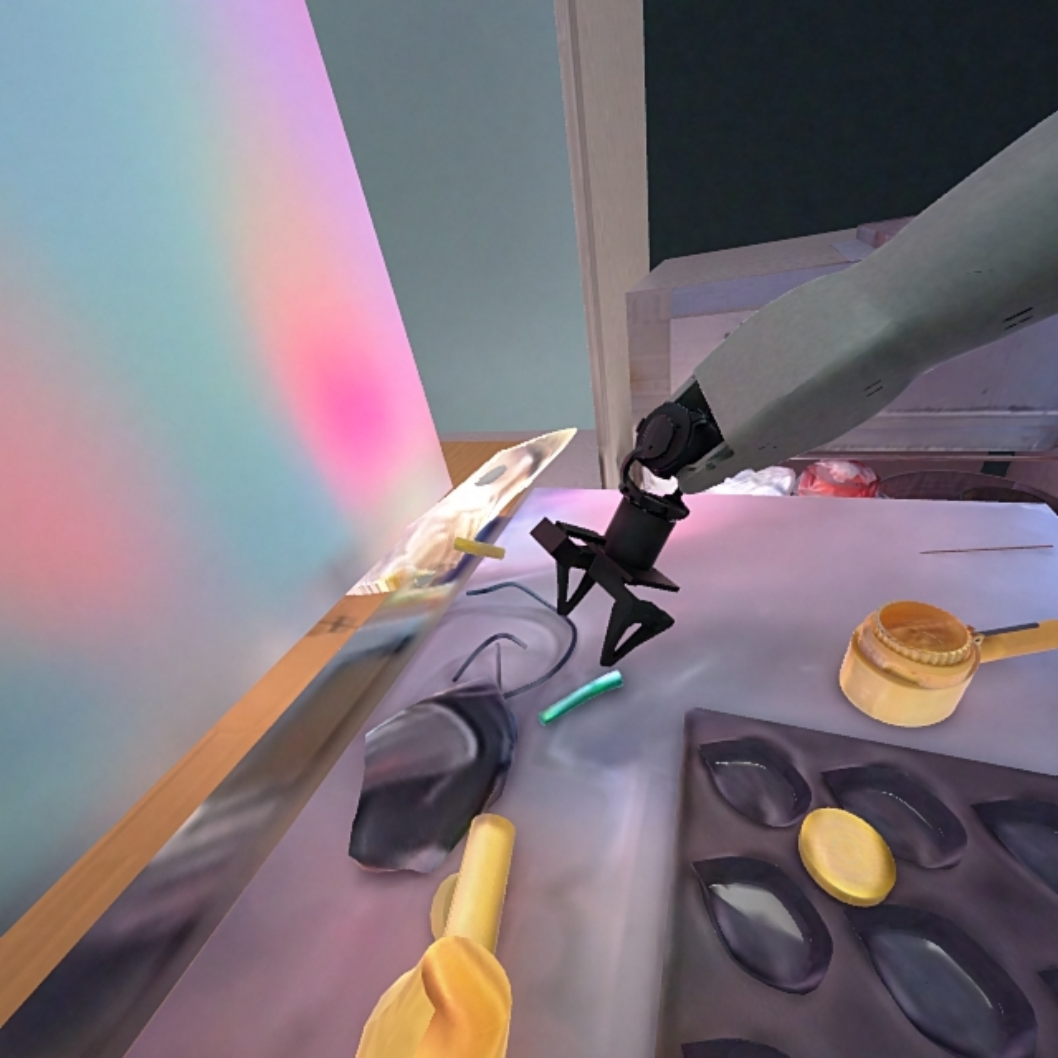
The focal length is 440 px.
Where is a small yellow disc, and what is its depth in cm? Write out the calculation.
Position in the image: (847, 876)
Edge pixels: (819, 884), (873, 829)
Size in pixels = sqrt((873 - 819)^2 + (884 - 829)^2) = 77 px
True size ≈ 5.7 cm
Depth = focal length * true size / size in pixels = 440 * 5.7 / 77 = 32.6 cm
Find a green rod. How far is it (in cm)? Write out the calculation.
Position in the image: (564, 705)
Edge pixels: (539, 718), (621, 676)
Size in pixels = sqrt((621 - 539)^2 + (718 - 676)^2) = 92 px
True size ≈ 10.5 cm
Depth = focal length * true size / size in pixels = 440 * 10.5 / 92 = 50.2 cm
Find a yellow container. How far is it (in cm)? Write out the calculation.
Position in the image: (919, 670)
Edge pixels: (940, 720), (954, 616)
Size in pixels = sqrt((954 - 940)^2 + (720 - 616)^2) = 105 px
True size ≈ 10.0 cm
Depth = focal length * true size / size in pixels = 440 * 10.0 / 105 = 41.9 cm
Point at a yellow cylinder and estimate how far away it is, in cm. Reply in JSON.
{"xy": [473, 896], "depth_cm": 32.7}
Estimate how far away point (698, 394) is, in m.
0.411
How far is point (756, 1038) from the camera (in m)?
0.264
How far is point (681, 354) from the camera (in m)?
1.282
